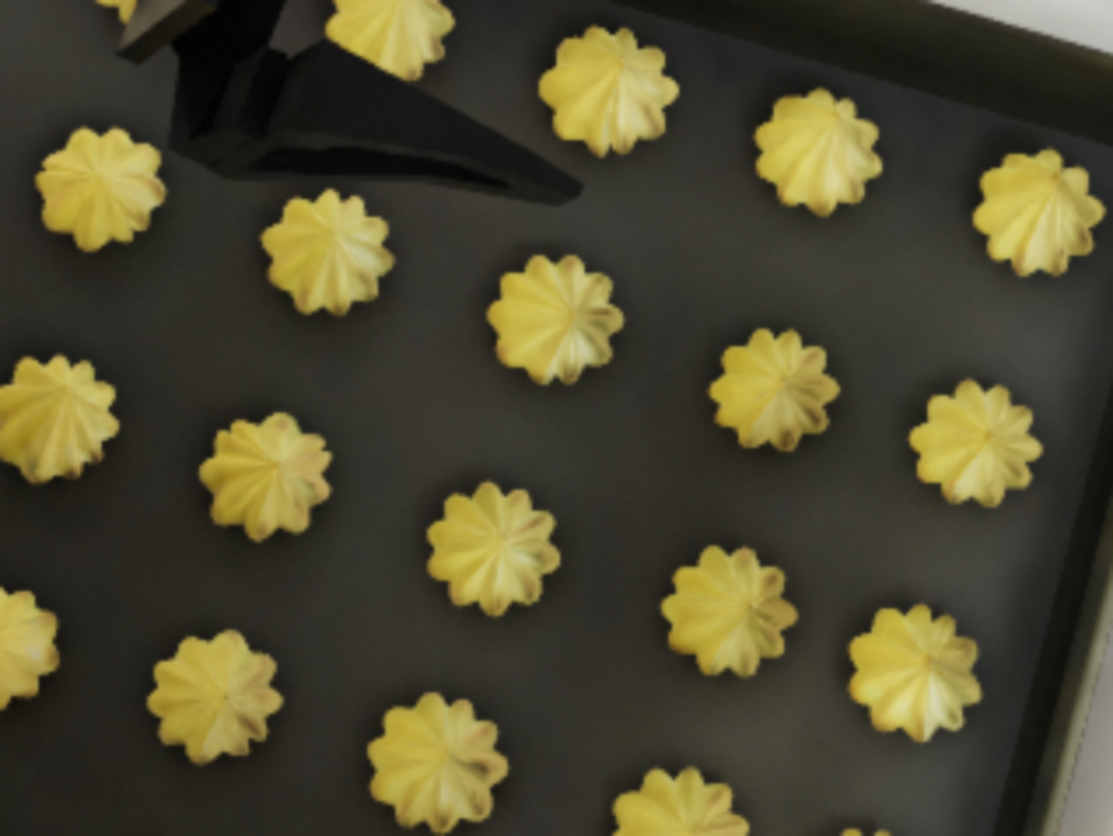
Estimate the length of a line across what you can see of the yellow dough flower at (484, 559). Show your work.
True size ≈ 3.3 cm
Endpoints: (455, 603), (528, 494)
Size in pixels = √((528 − 455)² + (603 − 494)²) = 131 px
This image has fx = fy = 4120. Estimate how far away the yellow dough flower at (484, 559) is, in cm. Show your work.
Distance = focal length × true size / size in pixels = 4120 × 3.3 / 131 = 103.8 cm
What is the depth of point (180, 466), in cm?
106.0
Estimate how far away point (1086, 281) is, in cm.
110.2
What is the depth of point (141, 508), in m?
1.056
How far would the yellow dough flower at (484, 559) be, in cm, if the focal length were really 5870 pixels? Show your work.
Distance = focal length × true size / size in pixels = 5870 × 3.3 / 131 = 147.9 cm
